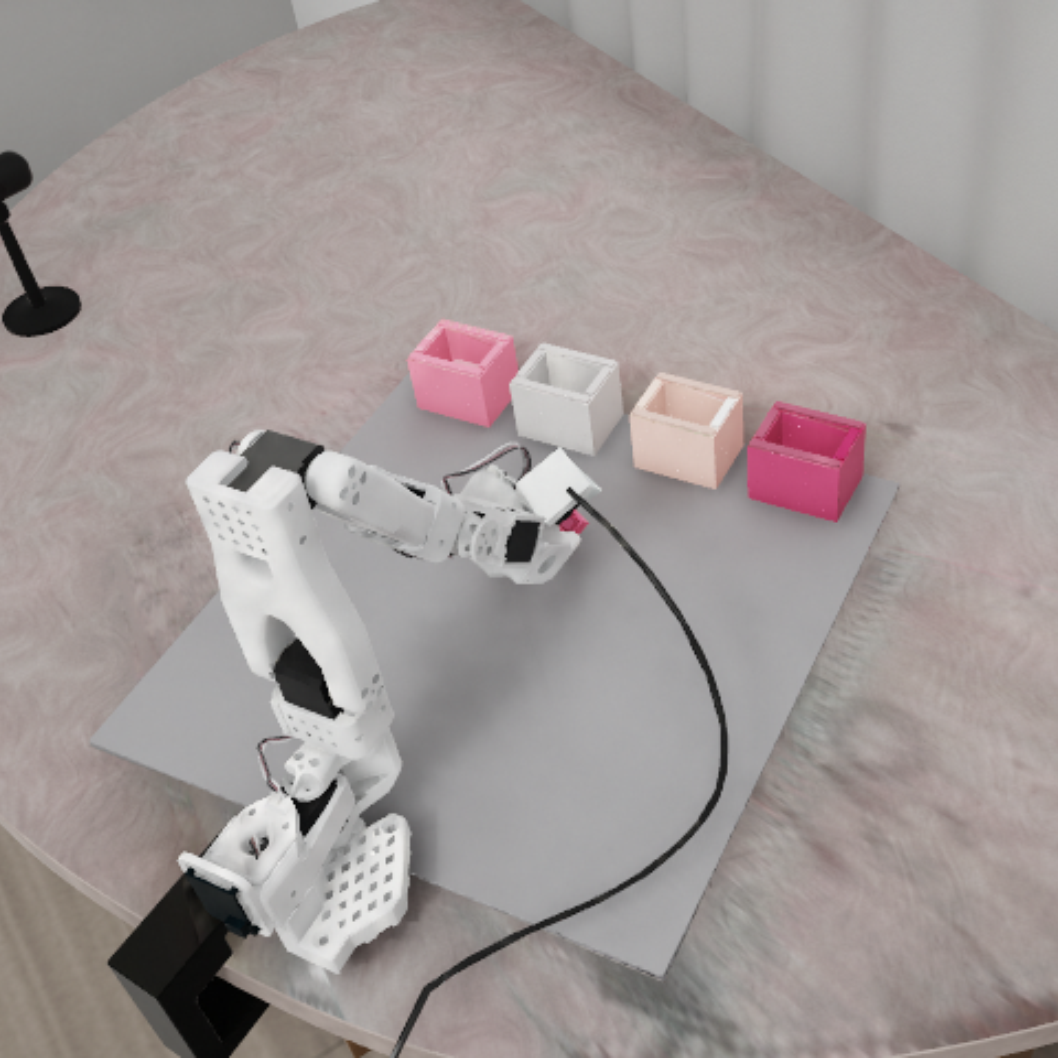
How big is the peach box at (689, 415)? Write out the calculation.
Actual size ≈ 6.7 cm
Edge pixels: (674, 478), (698, 381)
Size in pixels = √((698 − 674)² + (478 − 381)²) = 100 px
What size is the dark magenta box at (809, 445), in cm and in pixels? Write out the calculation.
Actual size ≈ 6.8 cm
Edge pixels: (793, 510), (818, 410)
Size in pixels = √((818 − 793)² + (510 − 410)²) = 103 px
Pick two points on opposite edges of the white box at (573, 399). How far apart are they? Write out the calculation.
Actual size ≈ 8.7 cm
Edge pixels: (509, 384), (623, 412)
Size in pixels = √((623 − 509)² + (412 − 384)²) = 117 px
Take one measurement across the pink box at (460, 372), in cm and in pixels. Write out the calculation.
Actual size ≈ 6.7 cm
Edge pixels: (450, 416), (472, 326)
Size in pixels = √((472 − 450)² + (416 − 326)²) = 93 px
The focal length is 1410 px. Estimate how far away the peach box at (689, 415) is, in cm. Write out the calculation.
Depth = focal length × actual size ÷ size in pixels = 1410 × 6.7 ÷ 100 = 94.5 cm
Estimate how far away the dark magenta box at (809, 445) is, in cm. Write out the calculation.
Depth = focal length × actual size ÷ size in pixels = 1410 × 6.8 ÷ 103 = 93.1 cm
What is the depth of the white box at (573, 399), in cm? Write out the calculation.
Depth = focal length × actual size ÷ size in pixels = 1410 × 8.7 ÷ 117 = 104.8 cm
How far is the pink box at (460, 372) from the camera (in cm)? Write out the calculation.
Depth = focal length × actual size ÷ size in pixels = 1410 × 6.7 ÷ 93 = 101.6 cm
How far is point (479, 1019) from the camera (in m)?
0.711
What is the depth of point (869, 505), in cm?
93.4
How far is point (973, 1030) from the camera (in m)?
0.686
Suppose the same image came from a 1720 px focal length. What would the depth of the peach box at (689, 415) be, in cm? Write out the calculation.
Depth = focal length × actual size ÷ size in pixels = 1720 × 6.7 ÷ 100 = 115.2 cm
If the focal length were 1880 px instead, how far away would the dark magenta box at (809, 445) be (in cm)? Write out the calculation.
Depth = focal length × actual size ÷ size in pixels = 1880 × 6.8 ÷ 103 = 124.1 cm
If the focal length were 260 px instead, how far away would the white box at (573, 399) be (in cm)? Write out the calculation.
Depth = focal length × actual size ÷ size in pixels = 260 × 8.7 ÷ 117 = 19.3 cm
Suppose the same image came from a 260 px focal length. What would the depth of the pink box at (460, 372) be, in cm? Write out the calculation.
Depth = focal length × actual size ÷ size in pixels = 260 × 6.7 ÷ 93 = 18.7 cm
